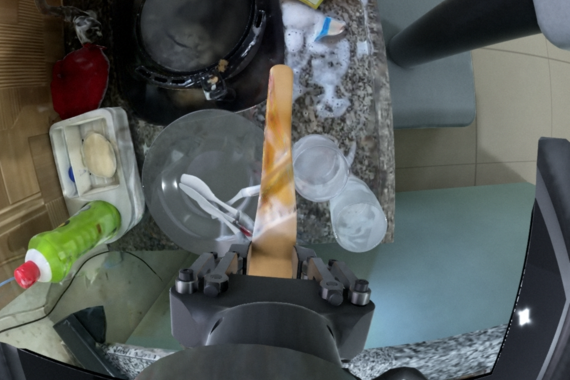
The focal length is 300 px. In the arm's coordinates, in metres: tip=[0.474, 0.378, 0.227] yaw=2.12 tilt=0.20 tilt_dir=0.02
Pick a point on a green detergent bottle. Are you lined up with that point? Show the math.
Green detergent bottle: pixel (82, 227)
Going straight down, the gripper lands at: (286, 184)
Error right in the image: about -0.277 m
Error up in the image: about -0.053 m
Image right, in the arm's axes = (cos(yaw), sin(yaw)) = (cos(2.12), sin(2.12)) = (-0.522, 0.853)
Image up, in the arm's axes = (-sin(yaw), cos(yaw)) = (-0.853, -0.522)
Move = error right * image right + error up * image up = -0.277 * (-0.522, 0.853) + (-0.053) * (-0.853, -0.522) = (0.190, -0.209) m
Target = tip + move = (0.474, 0.378) + (0.190, -0.209) = (0.664, 0.169) m
Distance to move = sqrt(0.190^2 + (-0.209)^2) = 0.282 m
Lined up (within 0.02 m)? 0.282 >= 0.02, so no
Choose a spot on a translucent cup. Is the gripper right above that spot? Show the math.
Translucent cup: pixel (359, 218)
Going straight down, the gripper lands at: (286, 184)
Error right in the image: about 0.111 m
Error up in the image: about -0.039 m
Image right, in the arm's axes = (cos(yaw), sin(yaw)) = (cos(2.12), sin(2.12)) = (-0.522, 0.853)
Image up, in the arm's axes = (-sin(yaw), cos(yaw)) = (-0.853, -0.522)
Move = error right * image right + error up * image up = 0.111 * (-0.522, 0.853) + (-0.039) * (-0.853, -0.522) = (-0.025, 0.115) m
Target = tip + move = (0.474, 0.378) + (-0.025, 0.115) = (0.449, 0.493) m
Distance to move = sqrt((-0.025)^2 + 0.115^2) = 0.118 m
Lined up (within 0.02 m)? 0.118 >= 0.02, so no
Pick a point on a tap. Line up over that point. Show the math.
Tap: pixel (87, 31)
Going straight down, the gripper lands at: (286, 184)
Error right in the image: about -0.313 m
Error up in the image: about 0.235 m
Image right, in the arm's axes = (cos(yaw), sin(yaw)) = (cos(2.12), sin(2.12)) = (-0.522, 0.853)
Image up, in the arm's axes = (-sin(yaw), cos(yaw)) = (-0.853, -0.522)
Move = error right * image right + error up * image up = -0.313 * (-0.522, 0.853) + 0.235 * (-0.853, -0.522) = (-0.037, -0.390) m
Target = tip + move = (0.474, 0.378) + (-0.037, -0.390) = (0.437, -0.012) m
Distance to move = sqrt((-0.037)^2 + (-0.390)^2) = 0.392 m
Lined up before the move (within 0.02 m)? 0.392 >= 0.02, so no
